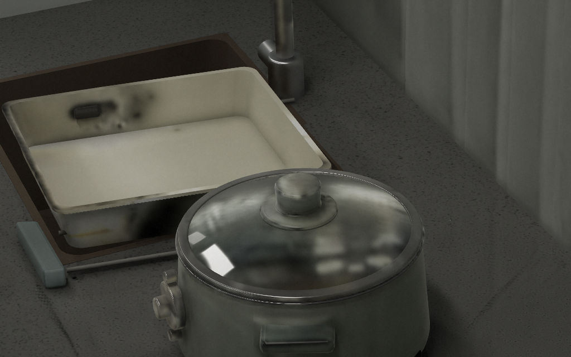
Is the spot at pixel x=184, y=96 more in the foreground than the pot lid at pixel x=236, y=234? (yes/no)

no

Estimate the distance from the camera to the drain rack at pixel x=186, y=127. I need it in meters. Answer in a sentence.

The z-distance from the camera to the drain rack at pixel x=186, y=127 is 2.23 m.

Need the farther of the spot at pixel x=290, y=313 and the spot at pixel x=10, y=102 from the camera. Answer in a sentence.

As for the spot at pixel x=290, y=313 and the spot at pixel x=10, y=102, the farther away is the spot at pixel x=10, y=102.

The spot at pixel x=234, y=96: more than 1 m from the lens or not? (yes/no)

yes

